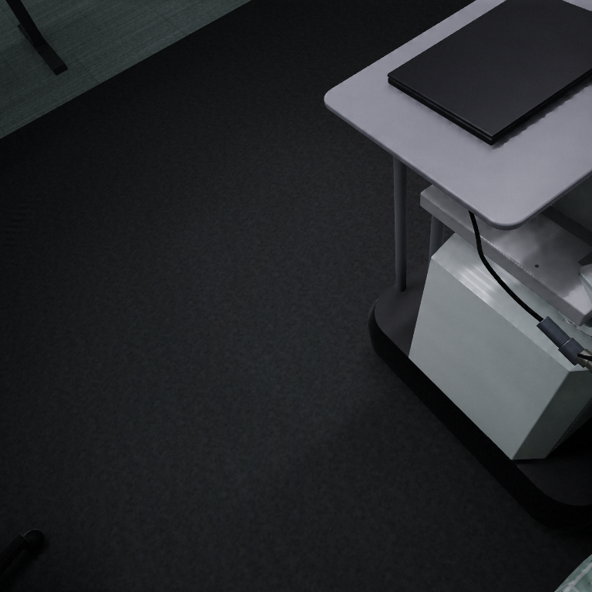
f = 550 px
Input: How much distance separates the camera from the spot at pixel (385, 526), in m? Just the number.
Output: 1.28
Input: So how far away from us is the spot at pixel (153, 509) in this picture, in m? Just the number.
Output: 1.41
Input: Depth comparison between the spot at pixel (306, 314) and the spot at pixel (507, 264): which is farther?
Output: spot at pixel (306, 314)
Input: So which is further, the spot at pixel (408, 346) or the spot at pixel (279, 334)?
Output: spot at pixel (279, 334)
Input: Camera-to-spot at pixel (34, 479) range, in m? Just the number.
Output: 1.53
